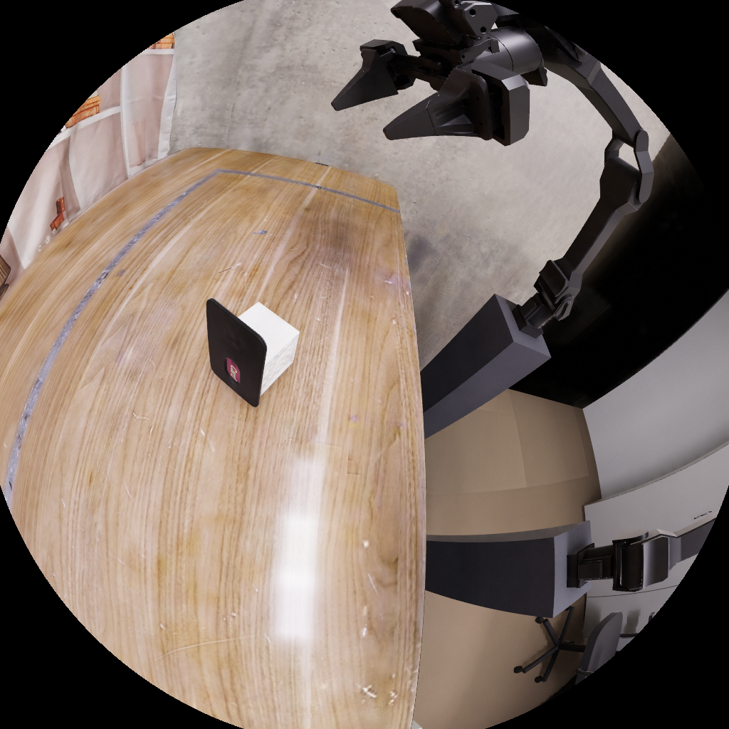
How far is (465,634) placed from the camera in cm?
74.6

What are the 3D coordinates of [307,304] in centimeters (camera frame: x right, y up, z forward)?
(-7.3, 7.6, 32.4)

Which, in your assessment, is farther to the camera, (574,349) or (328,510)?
(574,349)

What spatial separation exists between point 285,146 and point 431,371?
83.8cm

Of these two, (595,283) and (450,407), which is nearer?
(450,407)

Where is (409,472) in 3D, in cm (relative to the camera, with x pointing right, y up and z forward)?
(4.6, -11.1, 25.3)

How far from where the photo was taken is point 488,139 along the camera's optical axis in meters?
0.130

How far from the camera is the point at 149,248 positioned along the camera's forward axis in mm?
282

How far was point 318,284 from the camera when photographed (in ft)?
1.149

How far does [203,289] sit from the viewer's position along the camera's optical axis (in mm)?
281

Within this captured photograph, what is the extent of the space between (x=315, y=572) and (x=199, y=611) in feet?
0.368

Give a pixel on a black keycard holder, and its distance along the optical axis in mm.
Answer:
(238, 342), 179 mm

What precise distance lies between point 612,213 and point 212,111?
3.436 feet

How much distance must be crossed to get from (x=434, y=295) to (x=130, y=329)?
1.082 metres

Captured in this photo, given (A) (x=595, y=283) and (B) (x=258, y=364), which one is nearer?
(B) (x=258, y=364)

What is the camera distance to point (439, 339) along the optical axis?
4.370ft

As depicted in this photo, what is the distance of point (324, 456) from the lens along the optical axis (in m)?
0.235

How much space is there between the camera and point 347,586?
17.4 centimetres
